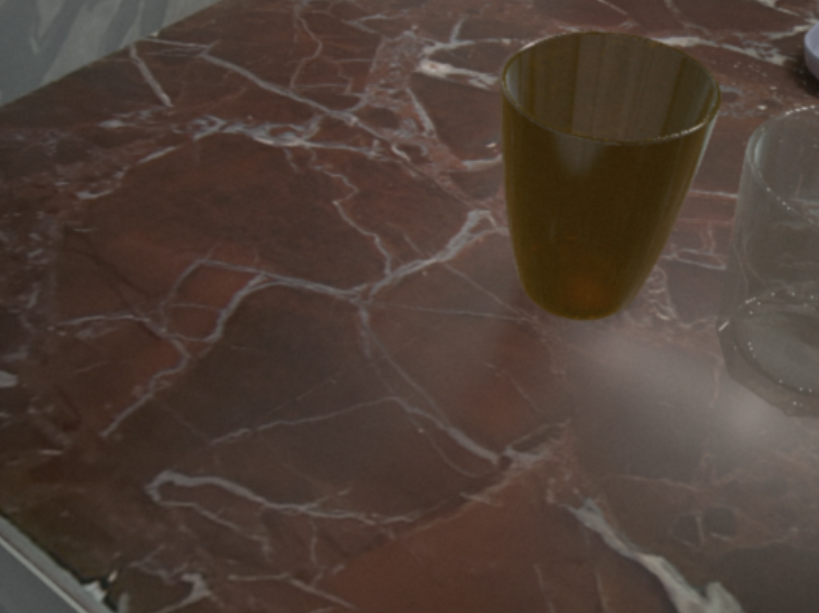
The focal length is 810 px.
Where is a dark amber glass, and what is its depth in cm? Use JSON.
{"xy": [599, 175], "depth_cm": 26.8}
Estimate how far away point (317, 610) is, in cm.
24.3
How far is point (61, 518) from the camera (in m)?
0.265
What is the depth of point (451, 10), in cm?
54.9
